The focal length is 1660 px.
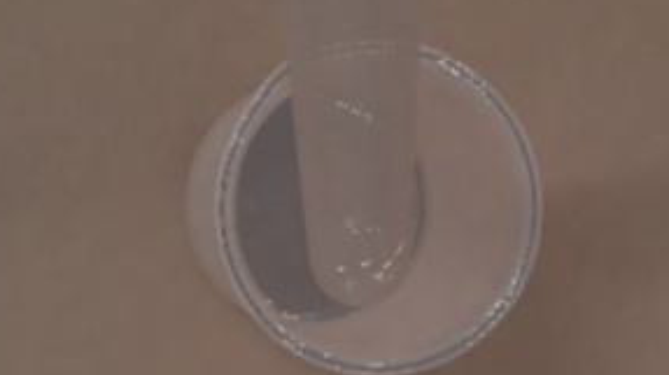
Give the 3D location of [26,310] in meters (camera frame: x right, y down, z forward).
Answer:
(-0.054, 0.022, 0.291)

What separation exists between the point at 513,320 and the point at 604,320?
0.060 feet

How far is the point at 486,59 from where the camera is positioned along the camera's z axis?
30.8 cm

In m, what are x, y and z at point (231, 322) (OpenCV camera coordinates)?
(-0.018, 0.024, 0.298)

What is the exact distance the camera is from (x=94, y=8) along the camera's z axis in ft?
0.962

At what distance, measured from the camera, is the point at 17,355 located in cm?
29.0

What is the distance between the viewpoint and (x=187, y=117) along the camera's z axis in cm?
29.7

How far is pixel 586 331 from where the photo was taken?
313 millimetres

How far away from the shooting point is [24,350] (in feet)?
0.953

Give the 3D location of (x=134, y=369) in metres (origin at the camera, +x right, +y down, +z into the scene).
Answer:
(-0.035, 0.032, 0.295)

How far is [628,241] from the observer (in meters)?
0.315

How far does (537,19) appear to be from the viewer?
1.019ft

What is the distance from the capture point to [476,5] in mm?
308

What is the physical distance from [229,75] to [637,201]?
82mm

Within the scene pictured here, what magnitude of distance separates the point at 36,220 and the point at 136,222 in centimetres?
1.7
